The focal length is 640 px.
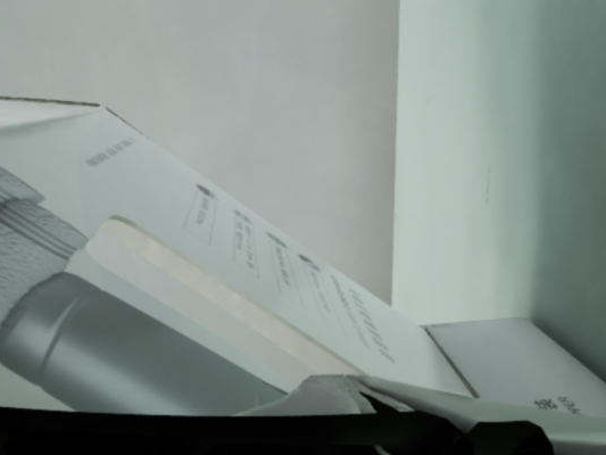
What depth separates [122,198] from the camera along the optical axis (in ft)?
0.651

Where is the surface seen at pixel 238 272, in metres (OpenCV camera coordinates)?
(-0.021, 0.015, 0.210)

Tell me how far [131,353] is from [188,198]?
0.496 feet

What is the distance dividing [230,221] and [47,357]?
0.589 feet

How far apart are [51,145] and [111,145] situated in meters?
0.055

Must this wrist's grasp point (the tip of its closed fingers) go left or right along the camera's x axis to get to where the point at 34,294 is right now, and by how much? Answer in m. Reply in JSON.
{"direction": "left", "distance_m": 0.053}

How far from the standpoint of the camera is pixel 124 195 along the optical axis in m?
0.204

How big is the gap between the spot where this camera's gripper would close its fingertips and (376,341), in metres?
0.164

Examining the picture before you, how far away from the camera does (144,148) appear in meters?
0.291

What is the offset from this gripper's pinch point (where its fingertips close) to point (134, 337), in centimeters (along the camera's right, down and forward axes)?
(-3.8, 0.0, 2.6)

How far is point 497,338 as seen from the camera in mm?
339

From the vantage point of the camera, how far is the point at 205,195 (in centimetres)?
28.8

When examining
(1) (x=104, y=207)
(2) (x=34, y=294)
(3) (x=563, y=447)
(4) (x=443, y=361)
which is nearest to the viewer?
(3) (x=563, y=447)

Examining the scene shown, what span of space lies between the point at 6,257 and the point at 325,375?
6.4cm

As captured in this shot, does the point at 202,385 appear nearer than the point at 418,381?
Yes

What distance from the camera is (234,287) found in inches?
7.53

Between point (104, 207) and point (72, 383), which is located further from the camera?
point (104, 207)

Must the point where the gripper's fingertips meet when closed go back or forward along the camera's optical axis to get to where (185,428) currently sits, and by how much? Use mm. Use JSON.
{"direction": "back", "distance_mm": 74}

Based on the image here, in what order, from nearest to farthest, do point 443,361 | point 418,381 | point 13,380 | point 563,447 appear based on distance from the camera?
point 563,447, point 13,380, point 418,381, point 443,361

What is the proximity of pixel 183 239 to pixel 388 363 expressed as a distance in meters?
0.089

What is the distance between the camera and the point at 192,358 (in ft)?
0.418

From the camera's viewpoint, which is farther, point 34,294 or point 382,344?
point 382,344

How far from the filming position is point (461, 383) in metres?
0.287

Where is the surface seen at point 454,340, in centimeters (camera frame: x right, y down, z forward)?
(8.0, 6.0, 34.0)

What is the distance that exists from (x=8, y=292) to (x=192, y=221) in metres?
0.127

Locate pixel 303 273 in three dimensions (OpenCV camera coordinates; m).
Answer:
(0.000, 0.020, 0.277)

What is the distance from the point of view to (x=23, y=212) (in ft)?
0.456
